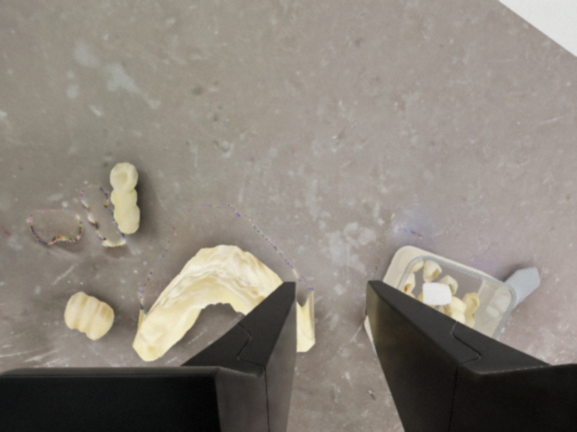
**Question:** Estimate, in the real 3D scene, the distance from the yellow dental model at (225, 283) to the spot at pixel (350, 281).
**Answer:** About 58 mm

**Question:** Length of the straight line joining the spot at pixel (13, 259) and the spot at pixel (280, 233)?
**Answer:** About 115 mm

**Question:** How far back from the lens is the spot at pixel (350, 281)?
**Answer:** About 151 mm

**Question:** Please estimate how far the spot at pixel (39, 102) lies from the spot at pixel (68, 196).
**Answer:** About 37 mm

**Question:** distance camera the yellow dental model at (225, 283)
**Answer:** About 126 mm

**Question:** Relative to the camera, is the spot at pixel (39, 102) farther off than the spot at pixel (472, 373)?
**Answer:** Yes

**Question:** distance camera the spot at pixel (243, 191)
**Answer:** About 138 mm

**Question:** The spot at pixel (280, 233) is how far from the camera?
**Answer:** About 143 mm

